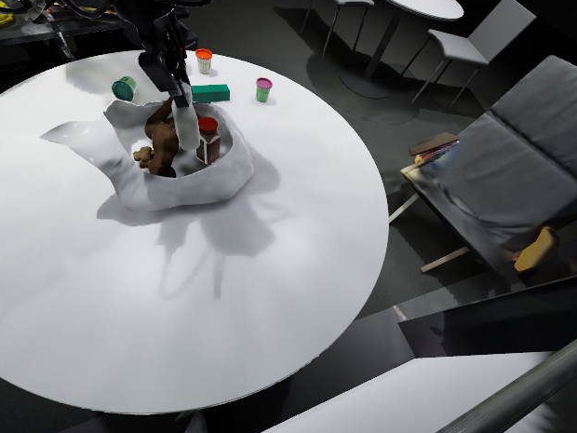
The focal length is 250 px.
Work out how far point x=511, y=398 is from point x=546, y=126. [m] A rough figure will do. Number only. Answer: 1.54
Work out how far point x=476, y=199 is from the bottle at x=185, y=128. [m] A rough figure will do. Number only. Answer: 1.58
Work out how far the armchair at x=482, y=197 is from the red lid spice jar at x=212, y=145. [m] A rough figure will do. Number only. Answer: 1.52
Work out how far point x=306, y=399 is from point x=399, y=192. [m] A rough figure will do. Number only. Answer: 1.41
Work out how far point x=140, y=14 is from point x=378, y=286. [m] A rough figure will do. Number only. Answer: 1.43
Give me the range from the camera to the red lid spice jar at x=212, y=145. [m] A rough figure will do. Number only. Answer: 0.57
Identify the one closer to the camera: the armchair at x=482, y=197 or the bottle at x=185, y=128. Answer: bottle
